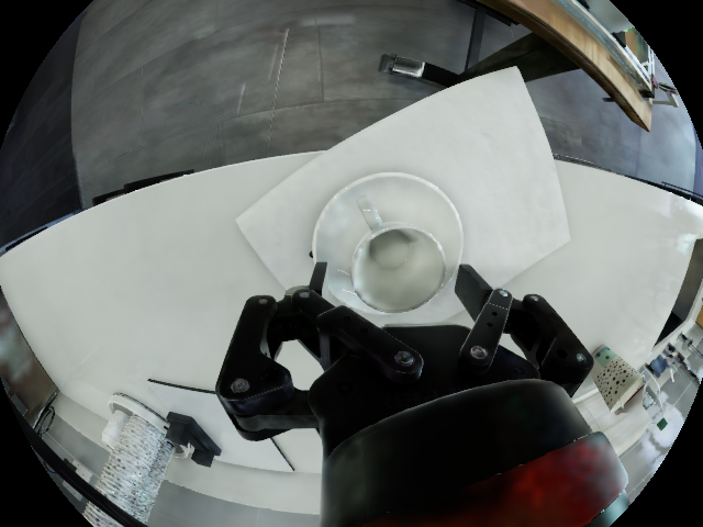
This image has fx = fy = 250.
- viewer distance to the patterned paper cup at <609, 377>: 23.6 centimetres
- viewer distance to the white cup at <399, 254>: 20.1 centimetres
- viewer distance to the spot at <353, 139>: 17.5 centimetres
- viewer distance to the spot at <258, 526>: 29.5 centimetres
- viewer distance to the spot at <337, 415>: 6.0 centimetres
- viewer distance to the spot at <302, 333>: 11.4 centimetres
